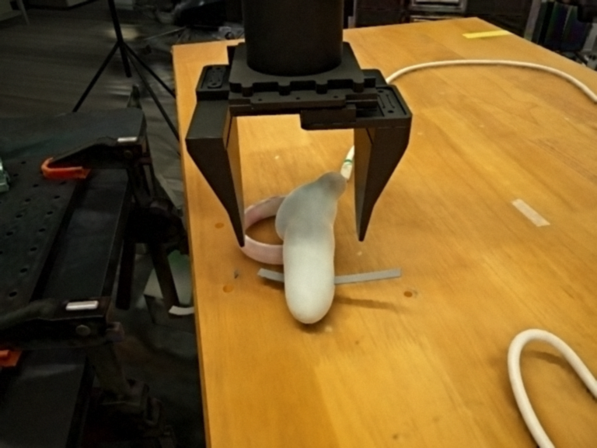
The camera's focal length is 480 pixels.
Operator: Depth check: which is nearer the camera, the hand controller at (317, 214) or the white rope at (533, 421)? Answer in a sentence.
Robot: Depth-wise, of the hand controller at (317, 214) and the white rope at (533, 421), the nearer is the white rope.
Operator: Is the spot at pixel (560, 390) at a shallower depth than the spot at pixel (535, 159)? Reply YES or NO.
Robot: YES
Operator: Report the depth difference of the spot at pixel (565, 302) with respect to the spot at pixel (270, 76). A rough figure will do. Answer in a sentence.
Robot: Measured from the camera, the spot at pixel (565, 302) sits behind the spot at pixel (270, 76) by 7 centimetres.
Operator: Straight-line distance, the spot at pixel (29, 344) to the white rope at (533, 421)? A rough figure will do. Answer in a sentence.
Robot: As the crow flies, the spot at pixel (29, 344) to the white rope at (533, 421) is 29 centimetres.
